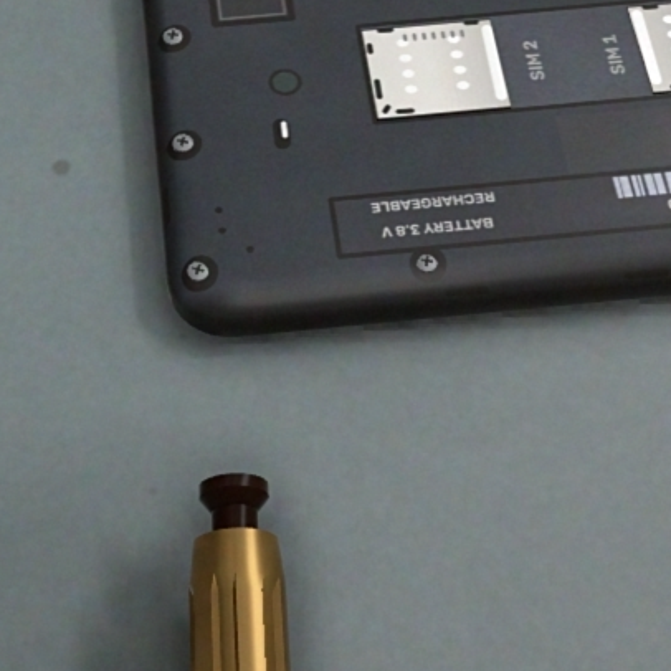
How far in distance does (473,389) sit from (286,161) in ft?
0.129

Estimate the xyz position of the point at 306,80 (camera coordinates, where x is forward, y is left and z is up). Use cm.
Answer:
(15.7, 0.4, 3.5)

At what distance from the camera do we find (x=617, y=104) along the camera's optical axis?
6.25 inches

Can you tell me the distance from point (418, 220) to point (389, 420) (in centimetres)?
2.7

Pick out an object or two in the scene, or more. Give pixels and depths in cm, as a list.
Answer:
- black mobile phone (359, 152): 15.2 cm

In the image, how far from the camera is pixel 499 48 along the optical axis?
0.531 ft

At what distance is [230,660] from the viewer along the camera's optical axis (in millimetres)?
111

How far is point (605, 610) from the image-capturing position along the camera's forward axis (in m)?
0.135

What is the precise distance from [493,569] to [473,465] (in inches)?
0.53

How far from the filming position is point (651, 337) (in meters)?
0.152

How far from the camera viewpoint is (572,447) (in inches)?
5.68

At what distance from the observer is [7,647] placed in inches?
5.01

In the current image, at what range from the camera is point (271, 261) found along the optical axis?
14.4 centimetres

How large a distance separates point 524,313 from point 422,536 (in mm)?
35

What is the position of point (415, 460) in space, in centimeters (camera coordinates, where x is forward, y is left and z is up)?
(14.2, -1.0, -1.6)
